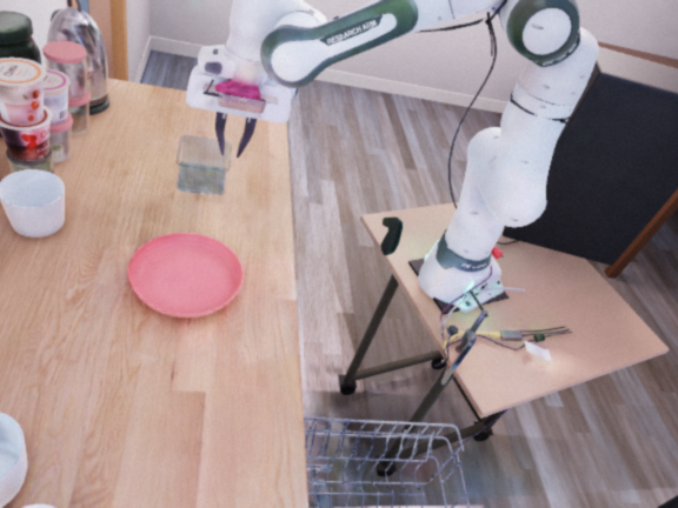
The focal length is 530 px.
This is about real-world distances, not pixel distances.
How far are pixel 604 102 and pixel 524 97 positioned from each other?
387 millimetres

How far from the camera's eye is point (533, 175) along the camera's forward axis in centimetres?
99.1

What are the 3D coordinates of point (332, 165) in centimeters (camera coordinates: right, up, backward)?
(-3.7, 49.2, -295.9)

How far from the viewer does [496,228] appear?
3.751 feet

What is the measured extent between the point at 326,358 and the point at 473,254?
3.287 ft

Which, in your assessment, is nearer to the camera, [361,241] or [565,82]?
[565,82]

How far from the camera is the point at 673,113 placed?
3.958ft

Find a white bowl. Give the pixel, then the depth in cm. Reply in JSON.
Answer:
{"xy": [39, 194], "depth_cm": 97.8}

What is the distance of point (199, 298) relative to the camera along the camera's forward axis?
0.930 meters

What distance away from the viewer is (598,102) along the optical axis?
121.4 cm

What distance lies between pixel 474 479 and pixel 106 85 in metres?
1.644

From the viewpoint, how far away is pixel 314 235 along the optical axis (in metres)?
2.508

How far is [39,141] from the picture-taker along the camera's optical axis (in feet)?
3.100

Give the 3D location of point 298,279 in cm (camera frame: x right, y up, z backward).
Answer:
(-17.5, -10.9, -228.4)

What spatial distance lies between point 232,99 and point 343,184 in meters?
1.911

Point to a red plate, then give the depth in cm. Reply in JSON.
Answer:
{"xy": [172, 272], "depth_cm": 95.7}

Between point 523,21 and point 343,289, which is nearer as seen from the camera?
point 523,21

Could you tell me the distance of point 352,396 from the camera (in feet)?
6.354

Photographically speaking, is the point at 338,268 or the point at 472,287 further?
the point at 338,268

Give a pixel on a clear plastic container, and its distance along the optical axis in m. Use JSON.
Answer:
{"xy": [197, 178], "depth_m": 1.101}
